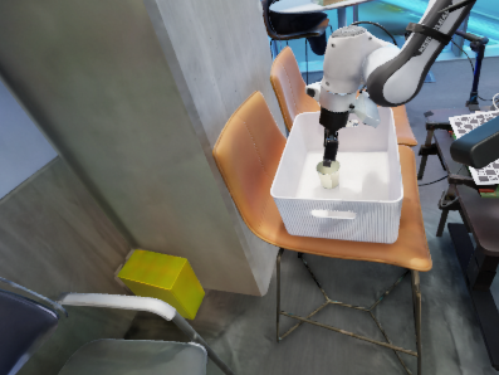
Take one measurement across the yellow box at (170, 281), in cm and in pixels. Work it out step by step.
Real size ~ 40.5 cm
Opposite edges: (126, 262), (203, 296)
Size in pixels = sqrt((203 - 126)**2 + (296 - 262)**2) = 84 px
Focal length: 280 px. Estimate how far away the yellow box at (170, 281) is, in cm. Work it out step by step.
Depth = focal length * real size / size in pixels = 280 * 40.5 / 84 = 135.0 cm
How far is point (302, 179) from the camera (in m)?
0.92
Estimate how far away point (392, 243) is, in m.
0.68
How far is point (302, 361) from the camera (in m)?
1.13
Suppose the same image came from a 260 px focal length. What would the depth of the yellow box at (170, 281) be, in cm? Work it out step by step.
Depth = focal length * real size / size in pixels = 260 * 40.5 / 84 = 125.4 cm
